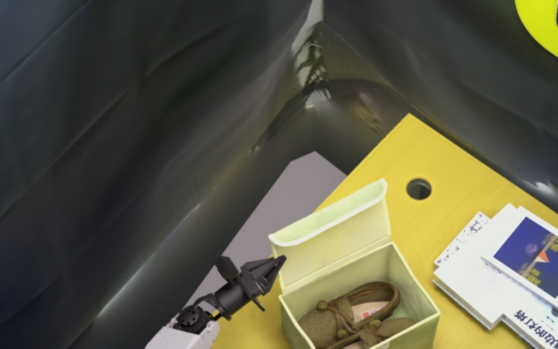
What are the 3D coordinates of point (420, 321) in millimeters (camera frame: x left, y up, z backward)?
(-295, -306, -3123)

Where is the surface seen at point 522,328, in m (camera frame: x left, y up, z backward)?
(-0.502, -0.317, -3.081)

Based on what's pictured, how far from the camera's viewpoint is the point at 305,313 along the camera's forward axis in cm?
318.5

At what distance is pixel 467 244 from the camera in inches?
125.55

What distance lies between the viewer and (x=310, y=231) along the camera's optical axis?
9.418 ft

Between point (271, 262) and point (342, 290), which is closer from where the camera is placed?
point (271, 262)

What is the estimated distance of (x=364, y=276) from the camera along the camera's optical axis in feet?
10.369

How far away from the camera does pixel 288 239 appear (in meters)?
2.865

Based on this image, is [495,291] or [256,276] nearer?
[256,276]

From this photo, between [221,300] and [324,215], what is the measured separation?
10.29 inches

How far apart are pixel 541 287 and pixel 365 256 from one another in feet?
1.222

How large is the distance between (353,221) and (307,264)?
0.419 ft

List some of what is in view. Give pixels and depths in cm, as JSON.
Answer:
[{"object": "white book", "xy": [481, 302], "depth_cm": 311.7}]

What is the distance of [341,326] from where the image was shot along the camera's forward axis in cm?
310.3

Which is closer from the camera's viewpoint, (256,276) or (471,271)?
(256,276)

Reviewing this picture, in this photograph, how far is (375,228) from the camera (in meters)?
3.024

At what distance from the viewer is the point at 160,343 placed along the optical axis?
2.881 meters

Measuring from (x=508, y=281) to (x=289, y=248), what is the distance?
512mm
